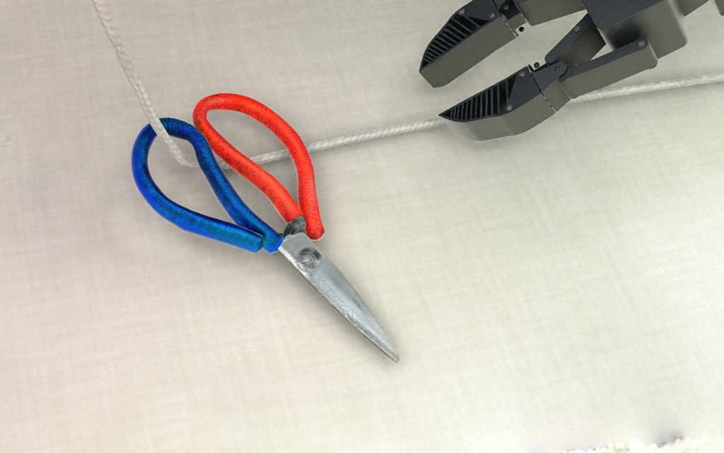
Tell me the distance from the camera to the cord near (139,92). Use a full sentence.
The cord near (139,92) is at a depth of 58.0 centimetres.
I'd like the distance from the camera to point (162,204). Use a full sentence.
The distance between the camera and point (162,204) comes out to 60.1 centimetres.
Give me the depth of point (444,46). Use a full sentence.
The picture puts point (444,46) at a depth of 68.0 centimetres.
please estimate depth for point (368,135)
Use a full sentence.
Measured from the camera, point (368,135) is 68.5 centimetres away.
For this image, determine the depth of point (462,111). Use a full sentence.
The estimated depth of point (462,111) from the camera is 65.6 centimetres.
